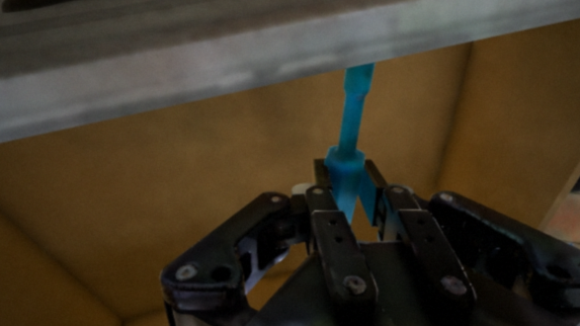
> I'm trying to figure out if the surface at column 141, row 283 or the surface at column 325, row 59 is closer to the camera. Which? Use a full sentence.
Of the surface at column 141, row 283 and the surface at column 325, row 59, the camera is closer to the surface at column 325, row 59.
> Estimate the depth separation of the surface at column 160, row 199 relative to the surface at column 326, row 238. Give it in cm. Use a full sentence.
Along the viewing axis, the surface at column 160, row 199 lies beyond the surface at column 326, row 238 by 15.6 cm.
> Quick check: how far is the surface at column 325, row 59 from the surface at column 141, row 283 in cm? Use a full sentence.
The estimated distance from the surface at column 141, row 283 to the surface at column 325, row 59 is 30.8 cm.
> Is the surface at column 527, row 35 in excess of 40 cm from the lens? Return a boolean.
false
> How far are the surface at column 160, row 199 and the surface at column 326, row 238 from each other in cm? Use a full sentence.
Between the surface at column 160, row 199 and the surface at column 326, row 238, the distance is 19.5 cm.
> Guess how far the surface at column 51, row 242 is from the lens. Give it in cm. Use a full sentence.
The surface at column 51, row 242 has a depth from the camera of 24.9 cm.
